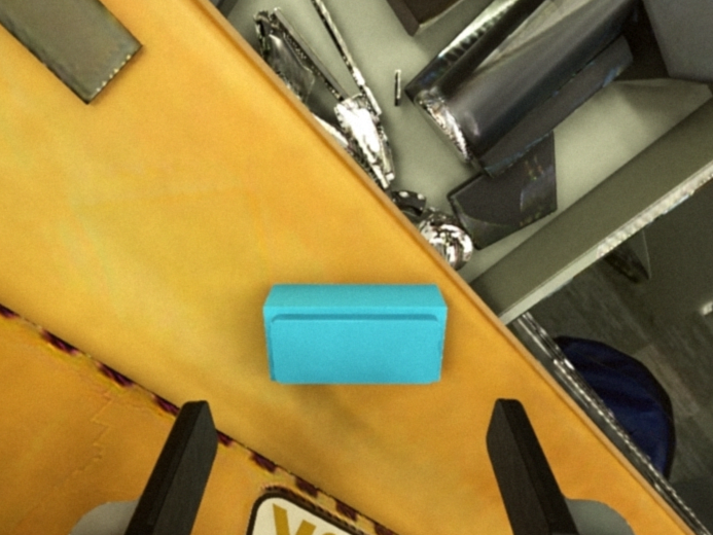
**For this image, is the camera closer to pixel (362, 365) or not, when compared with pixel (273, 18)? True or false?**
True.

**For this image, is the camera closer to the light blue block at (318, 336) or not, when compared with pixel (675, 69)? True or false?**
True.

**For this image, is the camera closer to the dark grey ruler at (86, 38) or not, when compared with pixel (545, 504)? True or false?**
False.

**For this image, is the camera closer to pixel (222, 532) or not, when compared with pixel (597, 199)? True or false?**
True.

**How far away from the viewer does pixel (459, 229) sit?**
10.3 inches.

